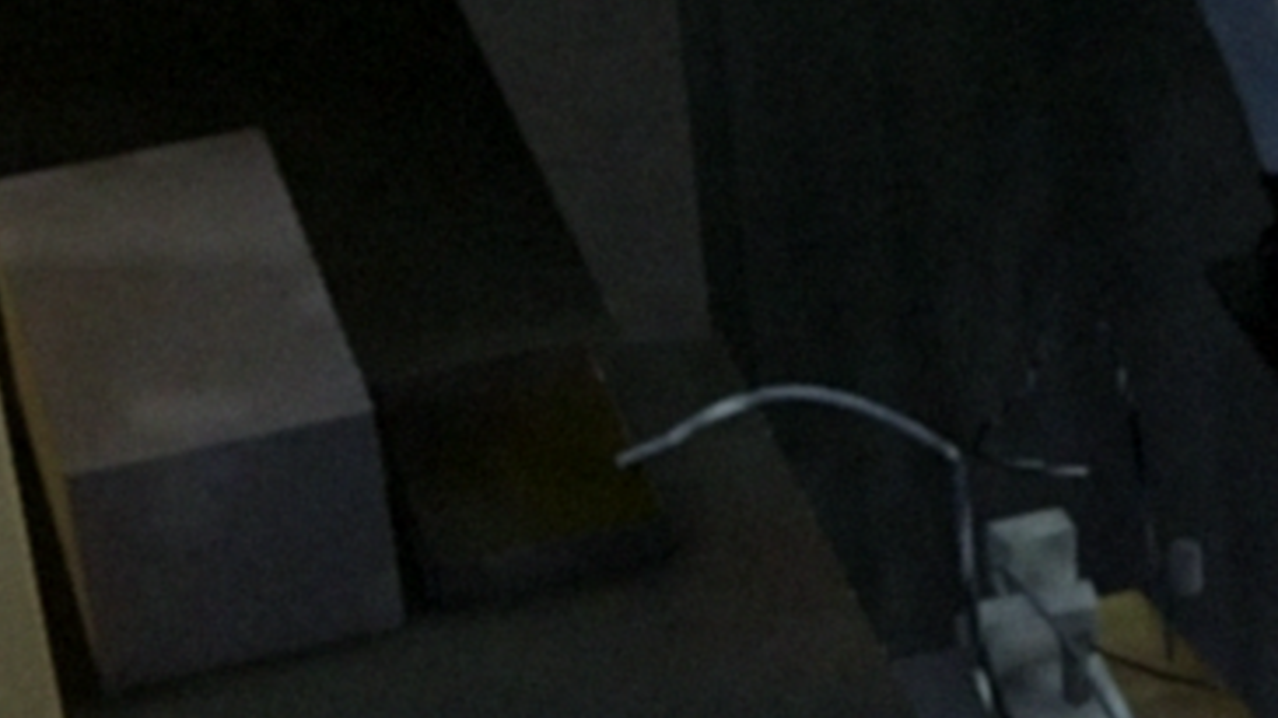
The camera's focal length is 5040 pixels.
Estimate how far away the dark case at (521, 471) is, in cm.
316.0
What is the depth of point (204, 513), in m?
3.010
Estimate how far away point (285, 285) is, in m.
3.131
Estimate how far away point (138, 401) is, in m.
3.033
